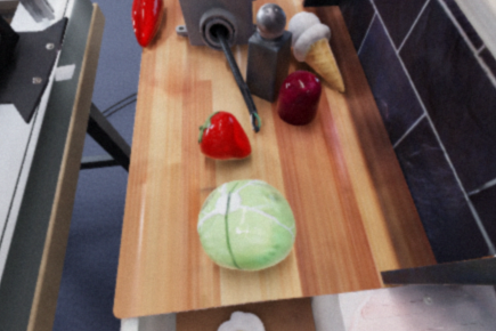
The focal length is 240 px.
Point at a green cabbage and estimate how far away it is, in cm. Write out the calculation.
Location: (252, 208)
Edges: (256, 180), (265, 268)
Apparent size = sqrt((265 - 256)^2 + (268 - 180)^2) = 88 px
True size: about 5.4 cm
Distance from the camera = focal length * true size / apparent size = 240 * 5.4 / 88 = 14.7 cm
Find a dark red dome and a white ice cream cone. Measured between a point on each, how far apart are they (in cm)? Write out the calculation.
Dark red dome: pixel (305, 97), depth: about 20.7 cm
White ice cream cone: pixel (320, 55), depth: about 24.1 cm
Offset across the image: about 6.0 cm
Depth offset = 24.1 - 20.7 = 3.4 cm
Straight-line distance = sqrt(offset across the image^2 + depth offset^2) = sqrt(6.0^2 + 3.4^2) = 6.9 cm
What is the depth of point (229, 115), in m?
0.19
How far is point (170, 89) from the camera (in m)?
0.25
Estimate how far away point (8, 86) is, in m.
0.23
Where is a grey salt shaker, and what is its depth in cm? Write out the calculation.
Location: (262, 63)
Edges: (247, 51), (290, 55)
Apparent size = sqrt((290 - 247)^2 + (55 - 51)^2) = 43 px
True size: about 4.0 cm
Distance from the camera = focal length * true size / apparent size = 240 * 4.0 / 43 = 22.3 cm
